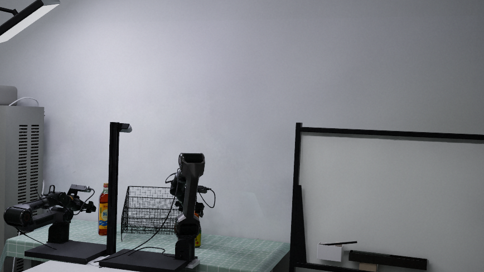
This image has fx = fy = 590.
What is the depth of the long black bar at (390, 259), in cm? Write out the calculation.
Physical span ≈ 30.3 cm
Edges: (349, 254), (427, 264)
Span in the image = √((427 - 349)² + (264 - 254)²) = 79 px
Distance = focal length × physical span / span in the image = 590 × 30.3 / 79 = 226.3 cm
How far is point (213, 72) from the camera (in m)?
3.037
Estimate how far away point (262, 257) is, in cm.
260.9
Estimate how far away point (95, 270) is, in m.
2.244
